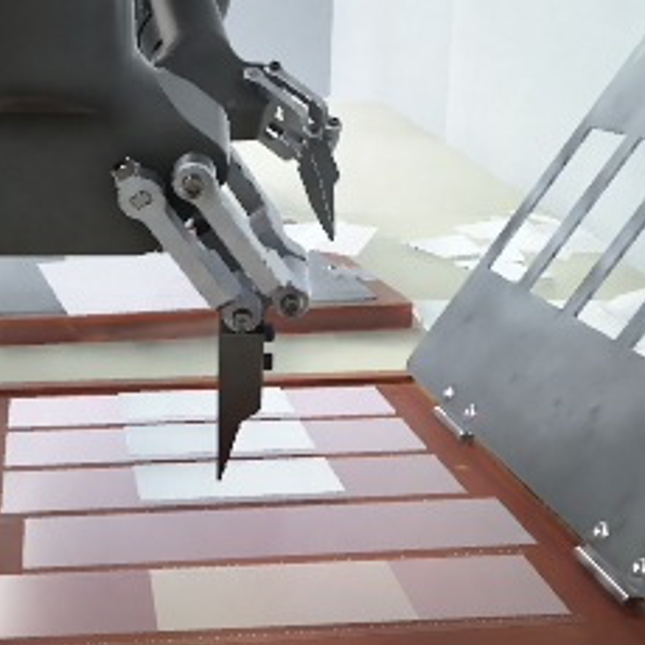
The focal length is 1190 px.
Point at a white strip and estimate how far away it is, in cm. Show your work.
Pixel: (253, 478)
Opposite edges: (137, 483), (335, 474)
Apparent span = sqrt((335 - 137)^2 + (483 - 474)^2) = 198 px
Real span: about 7.6 cm
Depth = focal length * real span / apparent span = 1190 * 7.6 / 198 = 45.7 cm
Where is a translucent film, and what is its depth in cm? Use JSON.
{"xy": [430, 472], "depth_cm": 46.1}
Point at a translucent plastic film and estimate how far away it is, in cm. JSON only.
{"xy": [203, 595], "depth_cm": 36.5}
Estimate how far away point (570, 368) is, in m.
0.446
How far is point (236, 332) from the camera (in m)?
0.314
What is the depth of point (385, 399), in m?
0.552
